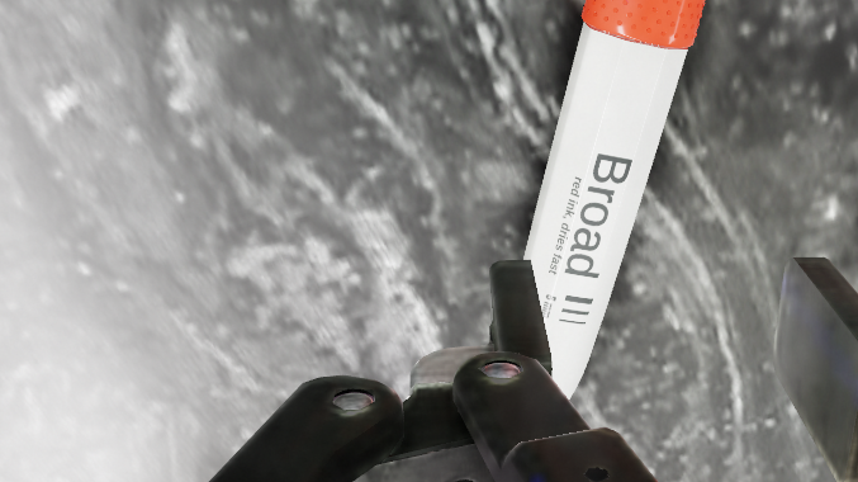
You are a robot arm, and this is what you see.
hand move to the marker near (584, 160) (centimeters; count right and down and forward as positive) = (-0.8, -1.4, +3.8)
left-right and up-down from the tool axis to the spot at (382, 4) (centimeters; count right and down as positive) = (-4.8, -4.2)
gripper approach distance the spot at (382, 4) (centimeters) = 5.2
